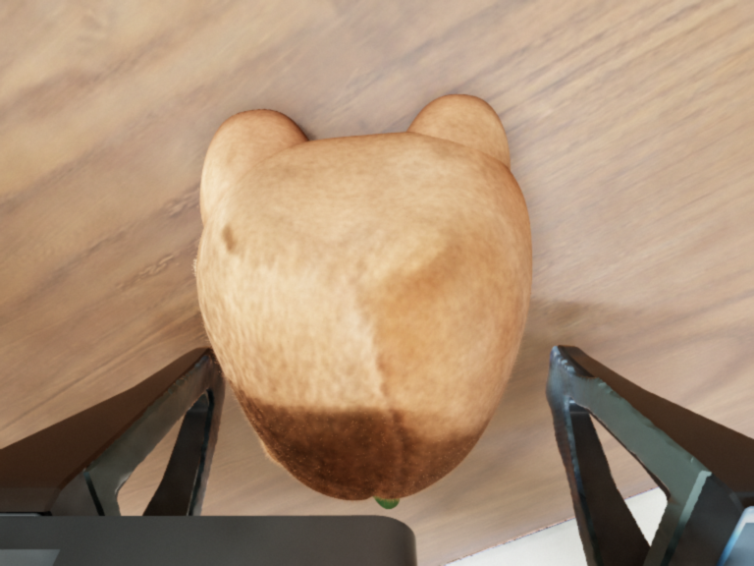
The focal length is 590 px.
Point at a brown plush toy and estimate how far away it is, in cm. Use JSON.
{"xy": [367, 286], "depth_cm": 11.4}
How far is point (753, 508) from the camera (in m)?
0.08
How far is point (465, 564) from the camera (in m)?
0.37
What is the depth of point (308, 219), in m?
0.12
